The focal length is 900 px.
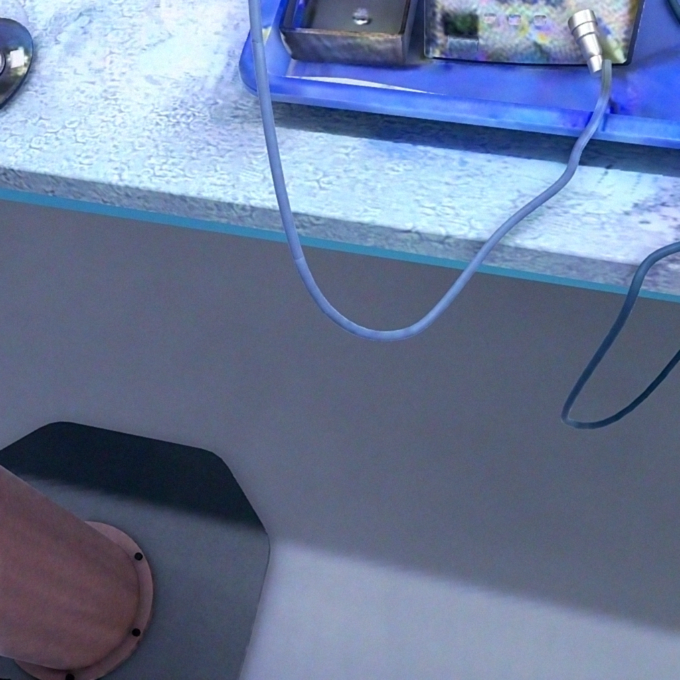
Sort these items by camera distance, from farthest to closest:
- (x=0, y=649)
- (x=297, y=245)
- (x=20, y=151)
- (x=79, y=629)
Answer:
(x=79, y=629)
(x=0, y=649)
(x=20, y=151)
(x=297, y=245)

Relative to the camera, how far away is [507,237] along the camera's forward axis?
0.559 m

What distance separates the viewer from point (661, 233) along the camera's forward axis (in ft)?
1.800

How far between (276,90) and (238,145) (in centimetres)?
4.9

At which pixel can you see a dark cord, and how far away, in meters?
[613, 331], 0.556 meters

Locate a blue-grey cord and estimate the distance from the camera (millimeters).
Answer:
[441, 306], 551 millimeters

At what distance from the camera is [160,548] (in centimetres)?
122.9

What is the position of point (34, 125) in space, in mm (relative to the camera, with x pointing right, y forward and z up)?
(-217, 638, 152)

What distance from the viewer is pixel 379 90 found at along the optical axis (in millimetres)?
576

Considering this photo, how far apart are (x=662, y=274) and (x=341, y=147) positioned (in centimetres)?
22.1

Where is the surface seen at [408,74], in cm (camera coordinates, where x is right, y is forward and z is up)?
(4.7, 61.7, 18.3)

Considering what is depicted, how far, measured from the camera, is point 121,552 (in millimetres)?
1175

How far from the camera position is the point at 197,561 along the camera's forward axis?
1.216m

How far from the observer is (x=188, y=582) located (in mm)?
1205

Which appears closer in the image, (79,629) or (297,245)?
(297,245)

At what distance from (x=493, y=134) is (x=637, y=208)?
106 millimetres

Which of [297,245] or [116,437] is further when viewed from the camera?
[116,437]

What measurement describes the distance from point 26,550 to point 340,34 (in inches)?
22.51

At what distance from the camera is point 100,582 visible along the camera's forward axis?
3.457 feet
